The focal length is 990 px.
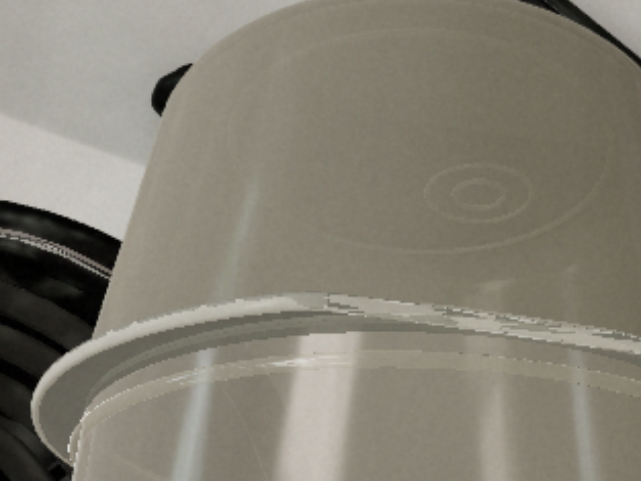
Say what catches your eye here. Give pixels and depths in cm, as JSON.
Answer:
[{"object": "translucent tub", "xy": [402, 408], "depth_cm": 9.0}]

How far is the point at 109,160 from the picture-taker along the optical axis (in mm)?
313

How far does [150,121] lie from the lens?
1.038ft

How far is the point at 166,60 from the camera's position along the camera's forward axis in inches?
12.77

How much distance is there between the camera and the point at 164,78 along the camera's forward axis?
0.289 meters

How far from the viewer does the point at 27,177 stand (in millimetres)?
313

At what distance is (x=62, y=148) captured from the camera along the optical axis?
1.036 feet
